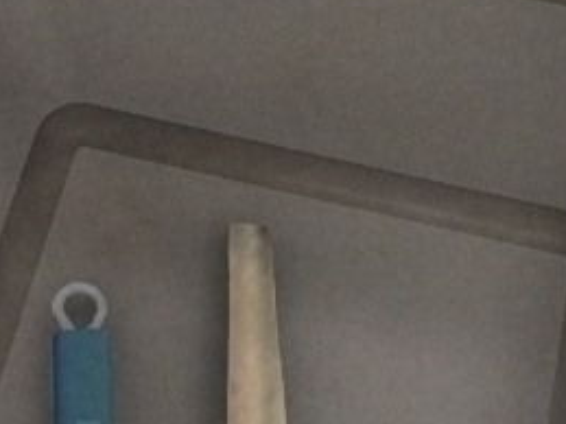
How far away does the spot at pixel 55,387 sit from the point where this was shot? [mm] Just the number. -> 155
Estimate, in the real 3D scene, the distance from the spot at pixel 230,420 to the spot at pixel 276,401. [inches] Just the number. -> 0.4
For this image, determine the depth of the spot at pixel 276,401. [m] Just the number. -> 0.156
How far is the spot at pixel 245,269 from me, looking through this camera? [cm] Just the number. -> 16.9
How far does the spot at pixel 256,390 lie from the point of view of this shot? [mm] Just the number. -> 156
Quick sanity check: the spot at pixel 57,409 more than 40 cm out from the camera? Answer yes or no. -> No.
